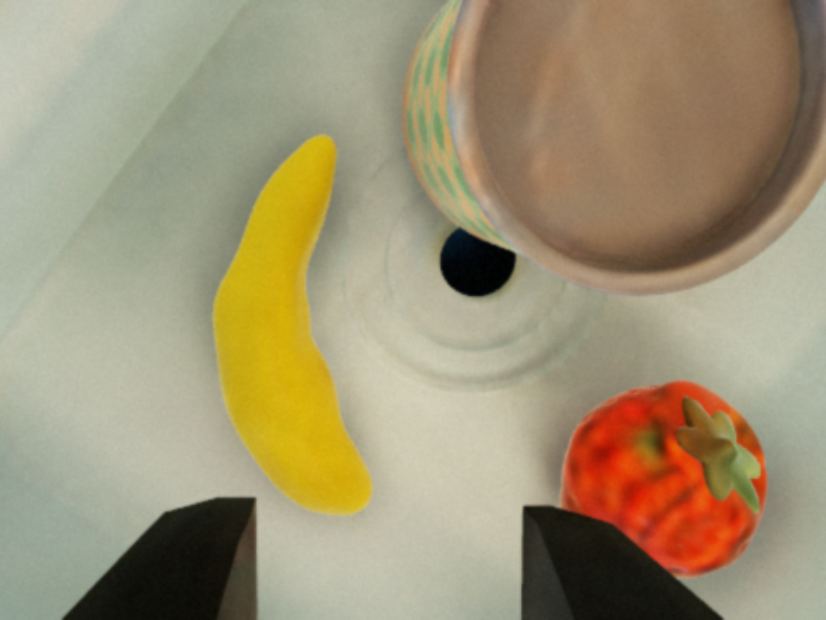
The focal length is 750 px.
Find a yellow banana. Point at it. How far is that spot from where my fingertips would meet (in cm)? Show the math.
Where the fingertips would meet: at (392, 567), depth: about 11.5 cm
Yellow banana: at (293, 405), depth: about 15.0 cm
Ahead = object depth - fingertip depth = 15.0 - 11.5 = 3.5 cm
Right of the fingertips: about -1.9 cm
Down from the fingertips: about -2.0 cm
Straight-line distance = sqrt(ahead^2 + right^2 + down^2) = sqrt(3.5^2 + (-1.9)^2 + (-2.0)^2) = 4.5 cm
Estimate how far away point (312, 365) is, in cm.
15.4
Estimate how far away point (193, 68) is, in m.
0.155
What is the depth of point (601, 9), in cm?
11.7
